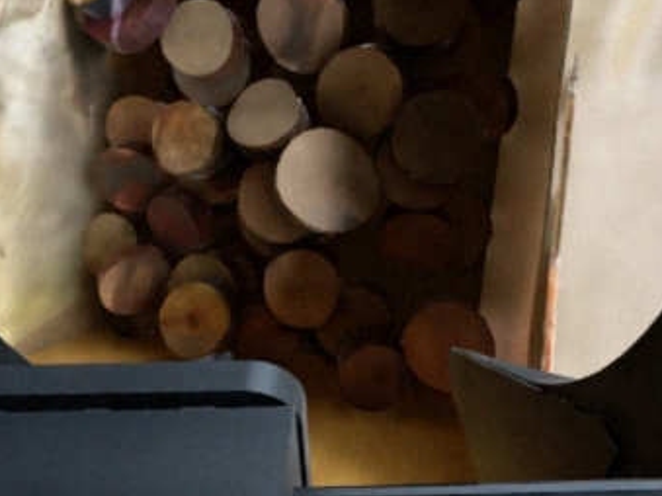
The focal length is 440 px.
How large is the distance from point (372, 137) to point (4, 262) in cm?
28.3

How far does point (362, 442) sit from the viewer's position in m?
0.29

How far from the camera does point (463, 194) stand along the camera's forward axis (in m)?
0.36

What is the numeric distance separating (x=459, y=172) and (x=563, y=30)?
4.00 inches

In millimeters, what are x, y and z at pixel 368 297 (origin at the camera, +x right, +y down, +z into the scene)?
(27, 32, 324)

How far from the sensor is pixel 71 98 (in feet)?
1.09

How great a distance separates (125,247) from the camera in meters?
0.36

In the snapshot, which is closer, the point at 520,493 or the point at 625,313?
the point at 520,493

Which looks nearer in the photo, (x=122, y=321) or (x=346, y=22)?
(x=346, y=22)

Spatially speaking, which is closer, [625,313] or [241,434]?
[241,434]

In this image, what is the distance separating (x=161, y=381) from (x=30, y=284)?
350mm

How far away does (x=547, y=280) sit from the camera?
0.653 feet

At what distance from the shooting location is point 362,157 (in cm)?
27.6

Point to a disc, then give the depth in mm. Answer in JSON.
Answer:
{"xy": [315, 293], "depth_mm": 307}

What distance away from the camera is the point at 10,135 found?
29.1 cm

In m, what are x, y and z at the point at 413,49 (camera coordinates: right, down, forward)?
(0.051, -0.122, 0.253)

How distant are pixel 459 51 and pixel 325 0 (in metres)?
0.09

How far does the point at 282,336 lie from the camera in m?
0.35
